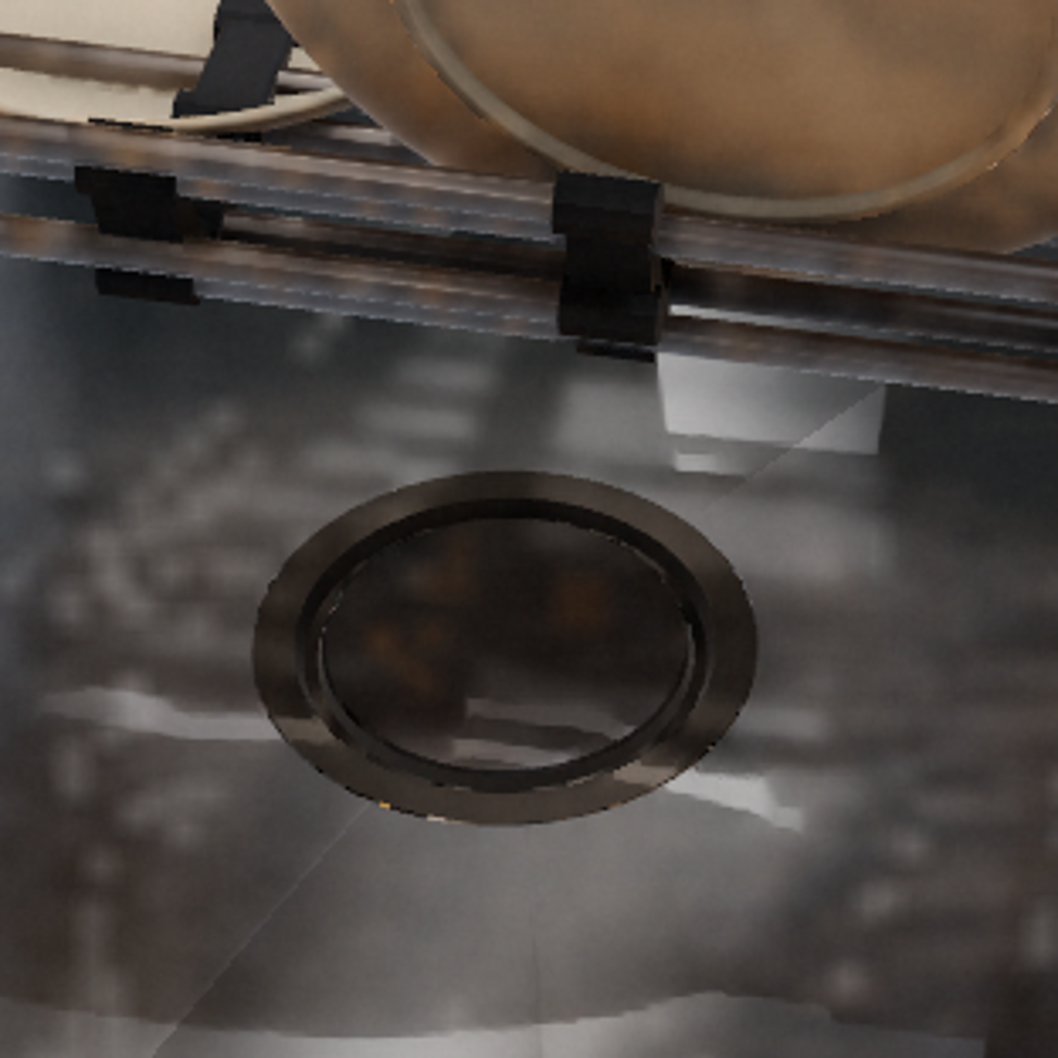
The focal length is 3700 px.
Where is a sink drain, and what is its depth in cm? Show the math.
Pixel: (483, 656)
Opposite edges: (322, 647), (687, 647)
Apparent span = 687 - 322 = 365 px
Physical span ≈ 8.1 cm
Distance = focal length × physical span / apparent span = 3700 × 8.1 / 365 = 82.1 cm
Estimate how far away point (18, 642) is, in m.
0.814
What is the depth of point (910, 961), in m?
0.758
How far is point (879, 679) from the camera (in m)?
0.820
